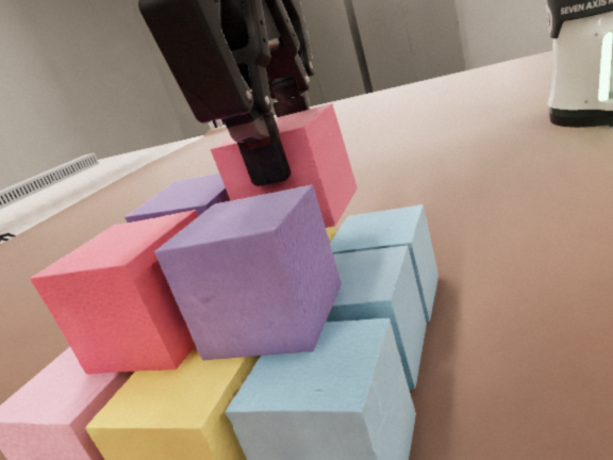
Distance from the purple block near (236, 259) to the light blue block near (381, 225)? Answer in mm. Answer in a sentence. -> My estimate is 147 millimetres.
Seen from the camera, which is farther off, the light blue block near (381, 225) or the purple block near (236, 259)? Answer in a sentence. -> I'd go with the light blue block.
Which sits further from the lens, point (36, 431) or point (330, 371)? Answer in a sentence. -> It would be point (36, 431).
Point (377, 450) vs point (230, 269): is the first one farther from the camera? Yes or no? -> no
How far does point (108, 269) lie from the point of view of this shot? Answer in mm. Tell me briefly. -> Maybe 224 millimetres.
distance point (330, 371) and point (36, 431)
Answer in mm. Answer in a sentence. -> That's roughly 148 millimetres.
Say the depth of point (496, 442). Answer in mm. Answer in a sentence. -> Its depth is about 214 millimetres.
